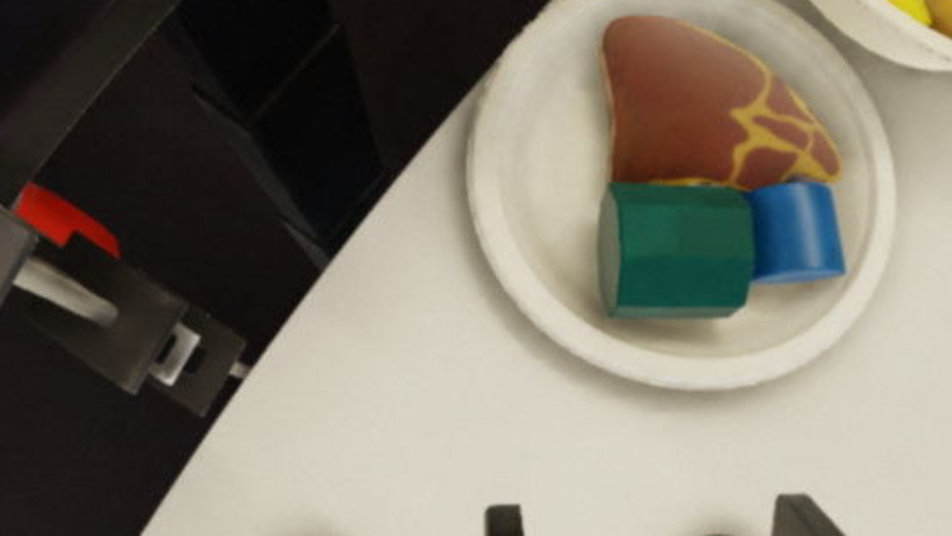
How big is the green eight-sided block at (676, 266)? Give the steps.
Physical size ≈ 4.1 cm
Endpoints: (676, 186), (676, 319)
Size in pixels = 319 - 186 = 133 px
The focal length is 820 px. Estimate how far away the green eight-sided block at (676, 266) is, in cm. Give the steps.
Distance = focal length * physical size / size in pixels = 820 * 4.1 / 133 = 25.3 cm
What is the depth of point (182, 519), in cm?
25.3
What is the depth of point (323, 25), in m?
0.368
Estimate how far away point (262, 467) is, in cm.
25.7
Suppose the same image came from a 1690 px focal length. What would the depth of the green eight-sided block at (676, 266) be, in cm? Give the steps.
Distance = focal length * physical size / size in pixels = 1690 * 4.1 / 133 = 52.1 cm
